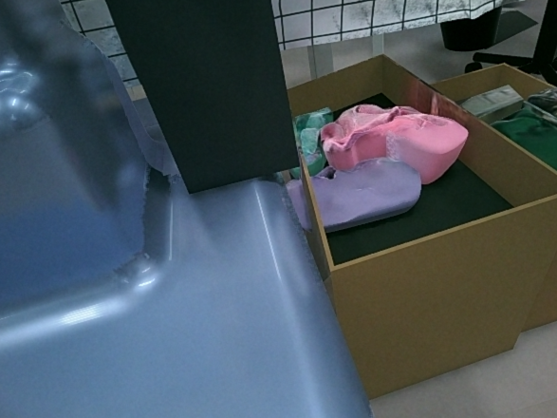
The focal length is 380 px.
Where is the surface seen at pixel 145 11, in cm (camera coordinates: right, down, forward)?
(-11.7, -17.3, 33.0)

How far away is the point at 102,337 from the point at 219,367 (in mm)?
116

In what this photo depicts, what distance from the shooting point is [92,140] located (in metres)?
0.331

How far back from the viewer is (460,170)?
1.827ft

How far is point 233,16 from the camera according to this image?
0.344m

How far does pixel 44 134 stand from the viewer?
267mm

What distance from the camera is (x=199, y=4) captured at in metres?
0.333

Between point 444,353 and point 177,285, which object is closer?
point 177,285

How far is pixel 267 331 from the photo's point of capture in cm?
30.2

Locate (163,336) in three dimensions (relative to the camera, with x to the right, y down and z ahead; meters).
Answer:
(-0.096, 0.107, 0.316)

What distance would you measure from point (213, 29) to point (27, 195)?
212mm

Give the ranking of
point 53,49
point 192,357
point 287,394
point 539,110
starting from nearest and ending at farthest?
point 287,394, point 192,357, point 53,49, point 539,110

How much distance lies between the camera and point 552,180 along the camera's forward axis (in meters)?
0.416

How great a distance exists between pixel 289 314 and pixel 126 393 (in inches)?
5.38

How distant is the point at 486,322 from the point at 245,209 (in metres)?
0.373

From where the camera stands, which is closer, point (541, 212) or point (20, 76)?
point (20, 76)

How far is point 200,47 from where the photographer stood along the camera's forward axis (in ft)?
1.167

